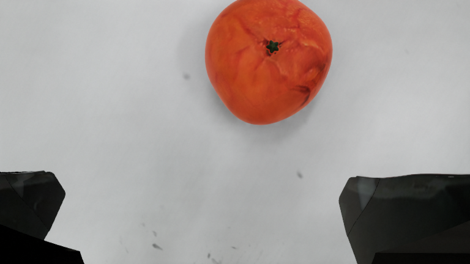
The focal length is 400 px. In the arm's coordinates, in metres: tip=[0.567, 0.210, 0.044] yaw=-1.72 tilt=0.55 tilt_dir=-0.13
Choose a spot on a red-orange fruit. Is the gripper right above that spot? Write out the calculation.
Red-orange fruit: at (279, 79)
Going straight down, the gripper lands at: (219, 135)
Gap right in the image ≈ 0.031 m
Gap up in the image ≈ 0.032 m
Image right, in the arm's axes = (cos(yaw), sin(yaw)) = (cos(-1.72), sin(-1.72)) = (-0.149, -0.989)
Image up, in the arm's axes = (-sin(yaw), cos(yaw)) = (0.989, -0.149)
Move = gap right · image right + gap up · image up = 0.031 · (-0.149, -0.989) + 0.032 · (0.989, -0.149) = (0.027, -0.035) m
Target = tip + move = (0.567, 0.210) + (0.027, -0.035) = (0.594, 0.175) m
Distance to move = √(0.027² + (-0.035)²) = 0.044 m
Lined up (within 0.02 m)? 0.044 ≥ 0.02, so no
